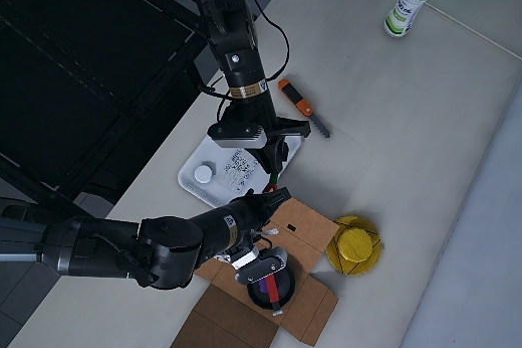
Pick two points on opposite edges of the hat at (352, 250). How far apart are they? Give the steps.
True size: about 13.2 cm
Edge pixels: (346, 274), (362, 218)
Size in pixels = sqrt((362 - 346)^2 + (274 - 218)^2) = 58 px
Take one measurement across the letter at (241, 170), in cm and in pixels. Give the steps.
True size: about 6.1 cm
Edge pixels: (228, 162), (249, 176)
Size in pixels = sqrt((249 - 228)^2 + (176 - 162)^2) = 25 px
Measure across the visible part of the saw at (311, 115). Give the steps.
True size: about 18.5 cm
Edge pixels: (280, 80), (330, 136)
Size in pixels = sqrt((330 - 280)^2 + (136 - 80)^2) = 75 px
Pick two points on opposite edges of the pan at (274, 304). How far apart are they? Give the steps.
True size: about 9.2 cm
Edge pixels: (255, 303), (295, 283)
Size in pixels = sqrt((295 - 255)^2 + (303 - 283)^2) = 45 px
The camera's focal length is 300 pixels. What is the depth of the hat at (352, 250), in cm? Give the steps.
Depth = focal length * true size / size in pixels = 300 * 13.2 / 58 = 68.3 cm
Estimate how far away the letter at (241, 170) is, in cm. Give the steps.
Depth = focal length * true size / size in pixels = 300 * 6.1 / 25 = 73.2 cm
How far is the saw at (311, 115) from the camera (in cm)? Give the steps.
Depth = focal length * true size / size in pixels = 300 * 18.5 / 75 = 74.0 cm
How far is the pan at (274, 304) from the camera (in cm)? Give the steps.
Depth = focal length * true size / size in pixels = 300 * 9.2 / 45 = 61.3 cm
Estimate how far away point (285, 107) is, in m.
0.751
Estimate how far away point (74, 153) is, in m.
0.689
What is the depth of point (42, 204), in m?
0.613
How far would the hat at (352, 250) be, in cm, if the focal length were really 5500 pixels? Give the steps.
Depth = focal length * true size / size in pixels = 5500 * 13.2 / 58 = 1251.7 cm
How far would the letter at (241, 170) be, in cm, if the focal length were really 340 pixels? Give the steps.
Depth = focal length * true size / size in pixels = 340 * 6.1 / 25 = 83.0 cm
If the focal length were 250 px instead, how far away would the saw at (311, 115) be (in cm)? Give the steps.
Depth = focal length * true size / size in pixels = 250 * 18.5 / 75 = 61.7 cm
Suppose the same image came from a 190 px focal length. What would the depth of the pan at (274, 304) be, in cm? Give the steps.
Depth = focal length * true size / size in pixels = 190 * 9.2 / 45 = 38.8 cm
